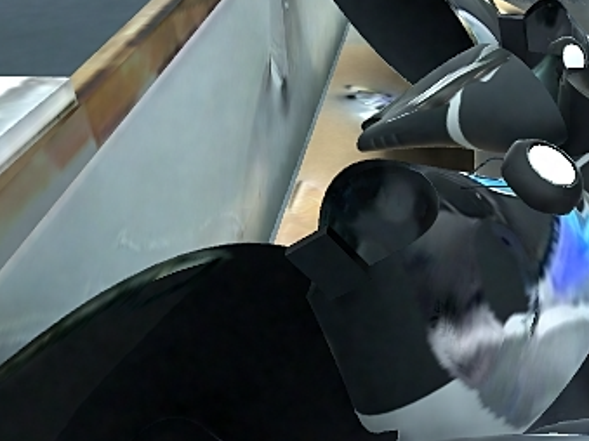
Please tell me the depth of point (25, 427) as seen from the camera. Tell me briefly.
Its depth is about 27.4 cm.

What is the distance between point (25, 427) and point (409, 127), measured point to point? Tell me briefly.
~31.1 cm

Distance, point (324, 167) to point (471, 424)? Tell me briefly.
About 33.8 cm apart.

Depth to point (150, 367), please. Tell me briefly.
Close to 32.9 cm.

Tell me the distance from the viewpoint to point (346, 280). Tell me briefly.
I'd say 26.9 cm.

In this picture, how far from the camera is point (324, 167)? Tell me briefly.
Point (324, 167) sits about 59.9 cm away.

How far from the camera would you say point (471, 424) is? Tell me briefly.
Point (471, 424) sits about 28.3 cm away.

